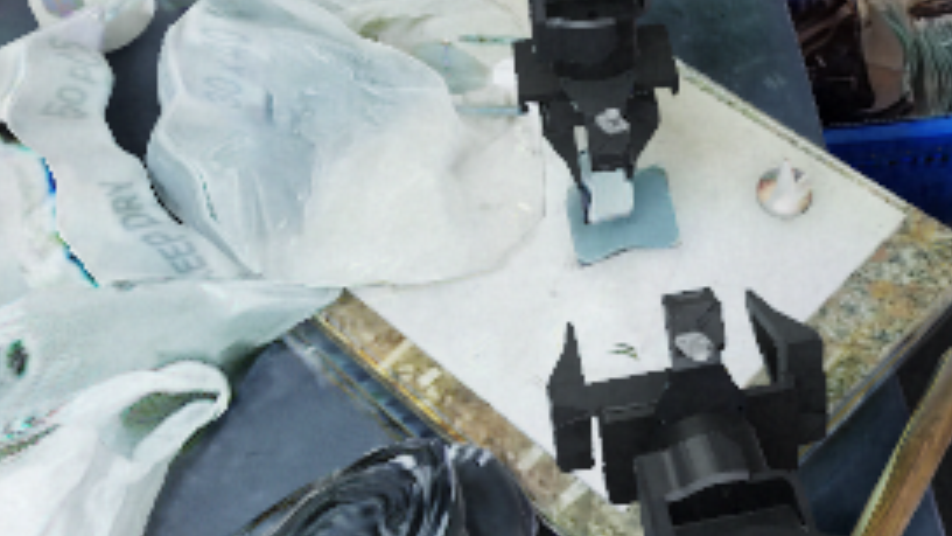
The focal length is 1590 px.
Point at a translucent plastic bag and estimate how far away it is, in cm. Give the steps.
Position in the image: (295, 141)
Endpoints: (157, 122), (542, 151)
Size in the image = sqrt((542 - 157)**2 + (151 - 122)**2) = 386 px
Physical size ~ 26.8 cm
Distance = focal length * physical size / size in the image = 1590 * 26.8 / 386 = 110.4 cm
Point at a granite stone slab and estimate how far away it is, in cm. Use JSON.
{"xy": [855, 338], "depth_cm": 100.4}
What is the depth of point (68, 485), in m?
0.914
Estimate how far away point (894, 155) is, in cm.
170.6
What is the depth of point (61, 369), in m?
1.001
